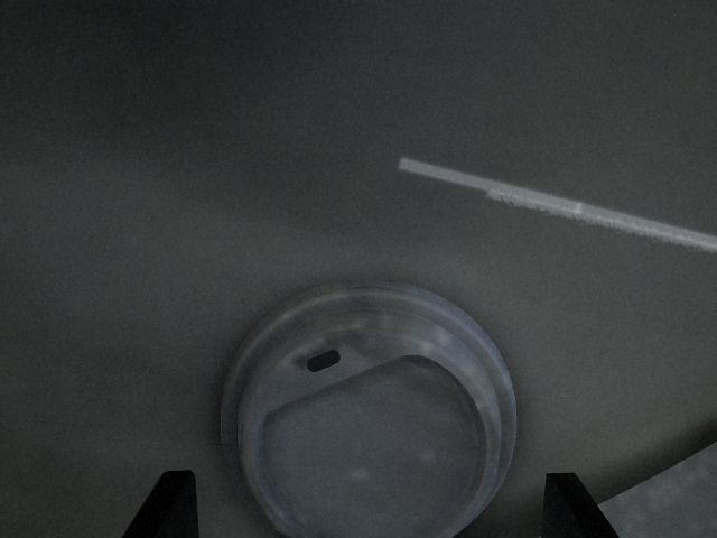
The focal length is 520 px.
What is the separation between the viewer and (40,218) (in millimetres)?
152

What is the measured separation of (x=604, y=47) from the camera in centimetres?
14.2

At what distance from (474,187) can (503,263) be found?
0.024 m

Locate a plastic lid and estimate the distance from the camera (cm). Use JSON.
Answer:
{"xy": [409, 409], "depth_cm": 15.0}

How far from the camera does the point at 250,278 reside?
0.156m

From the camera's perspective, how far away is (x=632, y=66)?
14.3cm

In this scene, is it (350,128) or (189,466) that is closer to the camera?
(350,128)

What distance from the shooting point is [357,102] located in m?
0.145

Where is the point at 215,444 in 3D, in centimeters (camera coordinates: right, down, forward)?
(-4.6, 5.6, 16.8)

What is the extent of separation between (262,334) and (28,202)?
0.254ft

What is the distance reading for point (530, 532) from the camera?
17.5 cm

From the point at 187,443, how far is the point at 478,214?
11.5cm

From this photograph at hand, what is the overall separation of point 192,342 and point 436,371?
0.074 m

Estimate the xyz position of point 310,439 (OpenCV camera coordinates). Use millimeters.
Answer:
(-14, 50, 153)

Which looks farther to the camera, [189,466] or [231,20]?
[189,466]

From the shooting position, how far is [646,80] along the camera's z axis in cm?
14.4

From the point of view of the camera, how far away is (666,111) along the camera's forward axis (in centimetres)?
14.6
